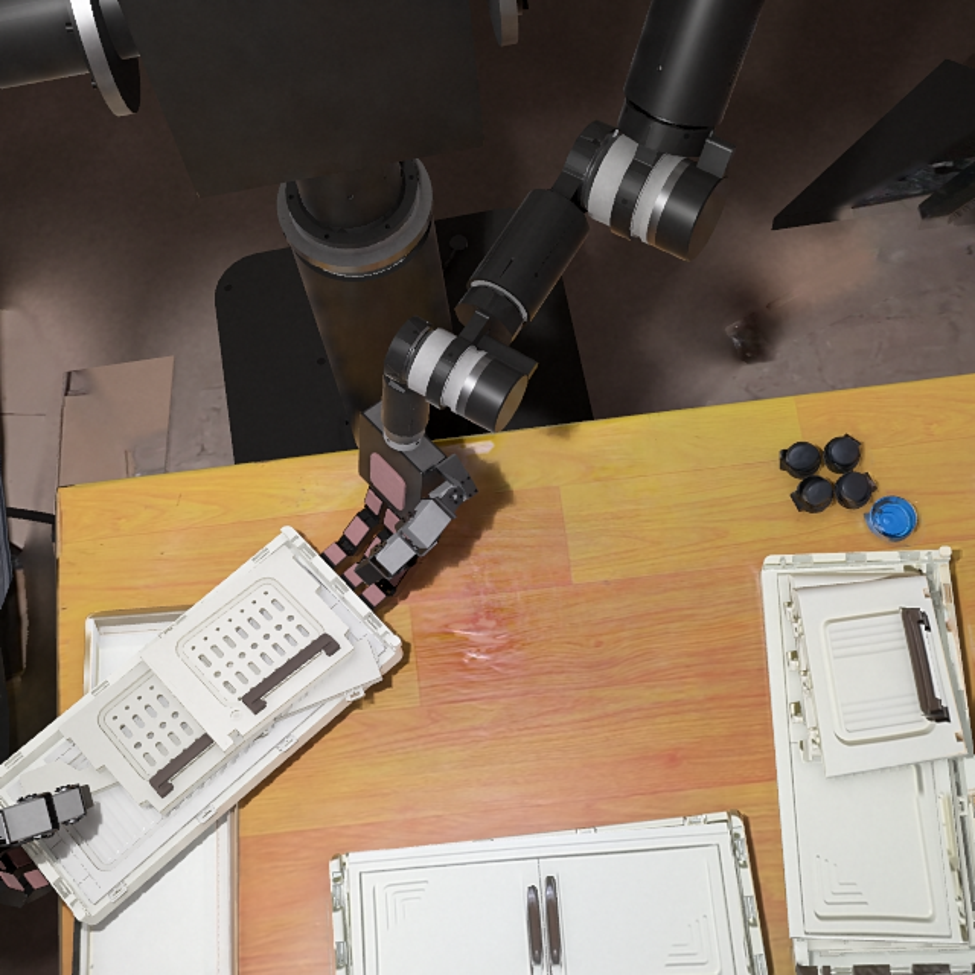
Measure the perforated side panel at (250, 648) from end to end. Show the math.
Real span: about 20.5 cm
Endpoints: (180, 703), (318, 595)
Span in the image = sqrt((318 - 180)^2 + (703 - 595)^2) = 175 px
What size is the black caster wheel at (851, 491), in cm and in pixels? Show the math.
Real span: about 5.5 cm
Endpoints: (839, 504), (869, 473)
Span in the image = sqrt((869 - 839)^2 + (504 - 473)^2) = 43 px
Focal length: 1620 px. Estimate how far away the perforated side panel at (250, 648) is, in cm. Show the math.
Depth = focal length * real span / span in the image = 1620 * 20.5 / 175 = 189.8 cm
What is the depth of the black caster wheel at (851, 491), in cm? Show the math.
Depth = focal length * real span / span in the image = 1620 * 5.5 / 43 = 207.2 cm
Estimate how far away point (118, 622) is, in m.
2.035
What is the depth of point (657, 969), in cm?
179.3
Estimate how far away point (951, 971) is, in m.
1.798
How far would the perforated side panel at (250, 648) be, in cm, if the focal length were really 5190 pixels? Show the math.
Depth = focal length * real span / span in the image = 5190 * 20.5 / 175 = 608.0 cm
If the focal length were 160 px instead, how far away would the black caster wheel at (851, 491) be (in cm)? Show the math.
Depth = focal length * real span / span in the image = 160 * 5.5 / 43 = 20.5 cm
